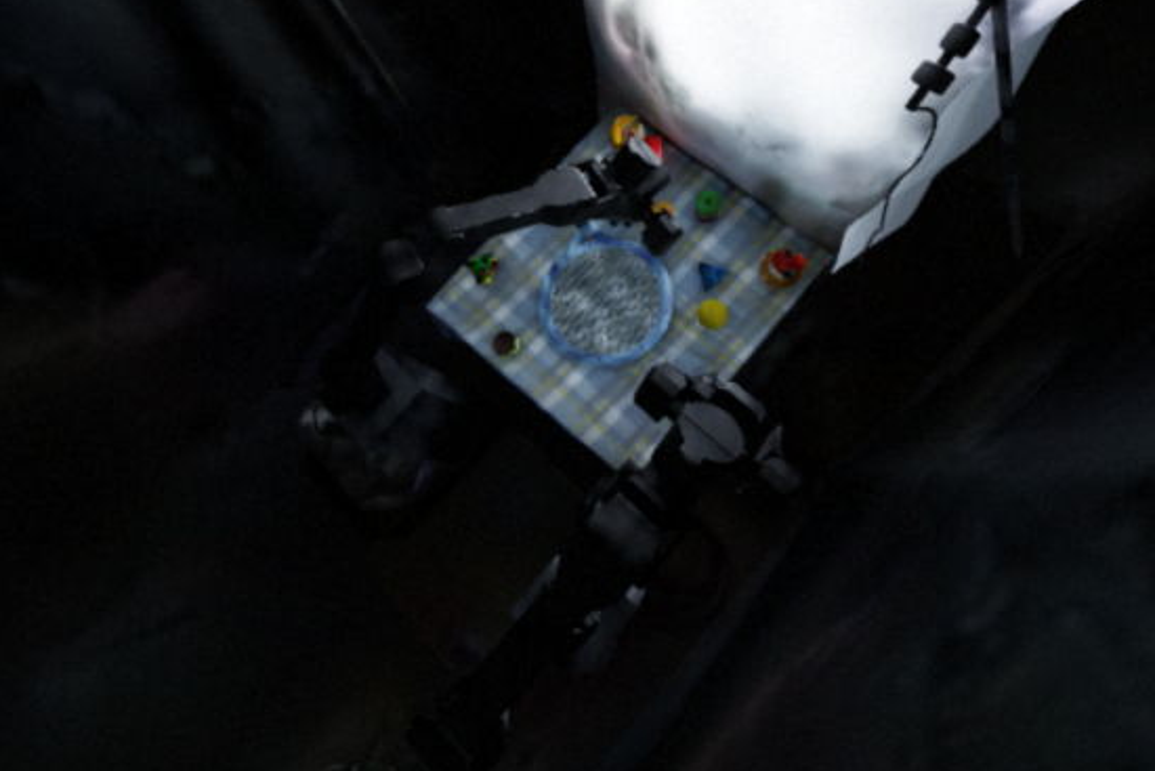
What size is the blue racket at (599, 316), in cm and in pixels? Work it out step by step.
Real size ≈ 23.0 cm
Opposite edges: (577, 361), (636, 242)
Size in the image = √((636 - 577)² + (361 - 242)²) = 133 px
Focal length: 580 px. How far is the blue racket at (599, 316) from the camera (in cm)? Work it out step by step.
Distance = focal length · real size / size in the image = 580 · 23.0 / 133 = 100.3 cm
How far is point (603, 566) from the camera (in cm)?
45.4
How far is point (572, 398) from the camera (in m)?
0.957
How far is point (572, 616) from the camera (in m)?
0.457
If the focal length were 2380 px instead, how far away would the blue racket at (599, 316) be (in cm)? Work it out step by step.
Distance = focal length · real size / size in the image = 2380 · 23.0 / 133 = 411.6 cm
